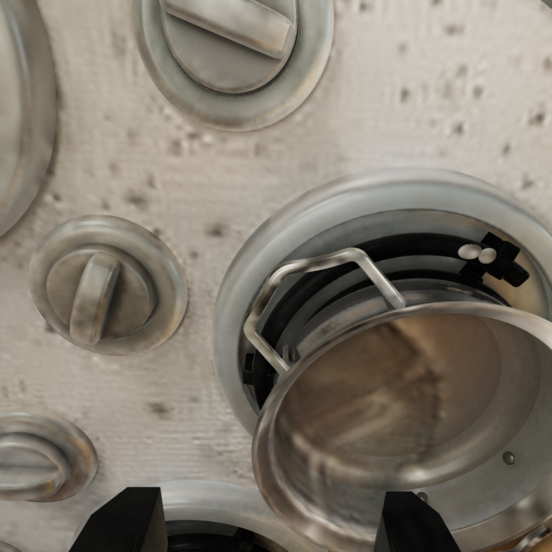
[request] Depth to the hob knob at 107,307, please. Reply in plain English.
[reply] About 136 mm.
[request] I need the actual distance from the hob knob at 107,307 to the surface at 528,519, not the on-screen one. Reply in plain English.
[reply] Roughly 150 mm.
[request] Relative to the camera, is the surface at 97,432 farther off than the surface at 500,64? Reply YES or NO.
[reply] YES
